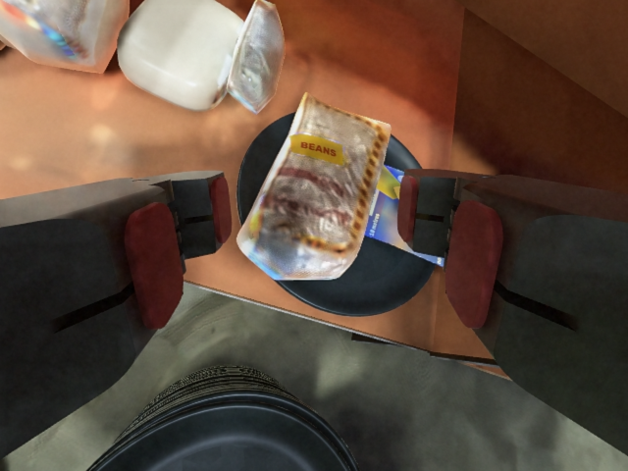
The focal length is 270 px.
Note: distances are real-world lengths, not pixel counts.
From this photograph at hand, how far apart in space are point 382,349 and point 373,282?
0.270m

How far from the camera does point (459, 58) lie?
20.90 inches

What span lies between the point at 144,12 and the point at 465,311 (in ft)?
1.257

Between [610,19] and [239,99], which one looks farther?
[610,19]

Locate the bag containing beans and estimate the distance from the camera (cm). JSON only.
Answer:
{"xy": [329, 166], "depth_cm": 25.6}

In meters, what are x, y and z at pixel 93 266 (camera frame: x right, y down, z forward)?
(-0.046, 0.006, 0.057)

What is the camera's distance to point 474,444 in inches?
20.54

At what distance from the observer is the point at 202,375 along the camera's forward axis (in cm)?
34.8

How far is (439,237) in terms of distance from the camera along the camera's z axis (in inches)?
5.06

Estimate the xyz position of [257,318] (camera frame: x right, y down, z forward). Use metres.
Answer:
(-0.096, 0.142, 0.462)

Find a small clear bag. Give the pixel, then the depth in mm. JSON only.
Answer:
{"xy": [261, 62], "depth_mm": 273}

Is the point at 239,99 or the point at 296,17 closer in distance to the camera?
the point at 239,99

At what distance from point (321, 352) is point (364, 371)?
0.091 m

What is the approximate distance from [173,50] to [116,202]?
0.289 metres

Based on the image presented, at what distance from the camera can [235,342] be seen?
440 millimetres

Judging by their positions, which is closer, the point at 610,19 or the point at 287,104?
the point at 287,104

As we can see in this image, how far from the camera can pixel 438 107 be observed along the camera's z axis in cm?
46.1

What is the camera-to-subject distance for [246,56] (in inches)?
10.56

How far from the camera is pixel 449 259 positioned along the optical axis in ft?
0.297
